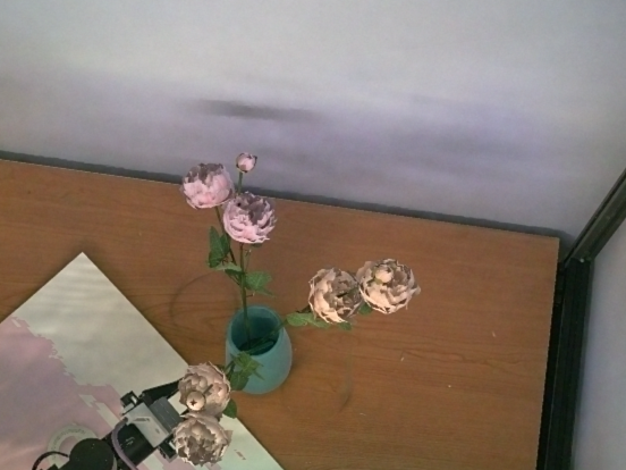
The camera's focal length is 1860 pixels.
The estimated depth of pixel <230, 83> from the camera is 2.33 m.
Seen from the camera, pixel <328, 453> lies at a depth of 2.65 m.
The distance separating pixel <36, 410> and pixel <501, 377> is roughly 0.67 m.
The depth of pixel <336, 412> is 2.66 m.
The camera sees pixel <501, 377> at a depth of 2.68 m.
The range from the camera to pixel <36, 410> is 2.64 m.
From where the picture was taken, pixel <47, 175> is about 2.74 m away.
